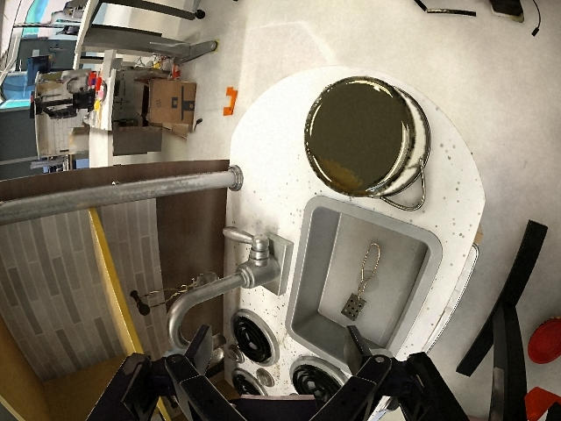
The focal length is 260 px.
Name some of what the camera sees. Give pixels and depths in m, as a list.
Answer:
- tap spout (199,294): 0.284 m
- sink basin (344,251): 0.388 m
- tap lever (240,236): 0.358 m
- silver pot (386,124): 0.195 m
- big carton (175,108): 1.385 m
- spatula (352,312): 0.381 m

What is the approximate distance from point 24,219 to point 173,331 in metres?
0.22

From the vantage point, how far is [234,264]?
1.550 feet

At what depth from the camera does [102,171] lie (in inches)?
10.72

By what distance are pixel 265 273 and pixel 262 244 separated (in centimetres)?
4.2

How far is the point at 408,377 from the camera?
0.302 feet

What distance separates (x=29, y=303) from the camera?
0.20 meters

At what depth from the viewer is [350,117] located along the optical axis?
216 mm

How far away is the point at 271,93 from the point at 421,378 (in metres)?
0.37

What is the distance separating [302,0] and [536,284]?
1405mm

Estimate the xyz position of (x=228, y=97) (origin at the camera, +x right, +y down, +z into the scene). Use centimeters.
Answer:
(-28.0, -60.4, 125.8)

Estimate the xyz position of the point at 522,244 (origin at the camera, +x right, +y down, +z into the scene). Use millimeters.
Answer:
(701, 98, 496)

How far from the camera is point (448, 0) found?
0.51 metres

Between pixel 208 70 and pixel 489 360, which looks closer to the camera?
pixel 489 360

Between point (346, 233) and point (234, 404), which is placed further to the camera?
point (346, 233)

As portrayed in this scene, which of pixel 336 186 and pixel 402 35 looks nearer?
pixel 336 186

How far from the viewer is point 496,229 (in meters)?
0.58

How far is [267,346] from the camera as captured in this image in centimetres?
43.2
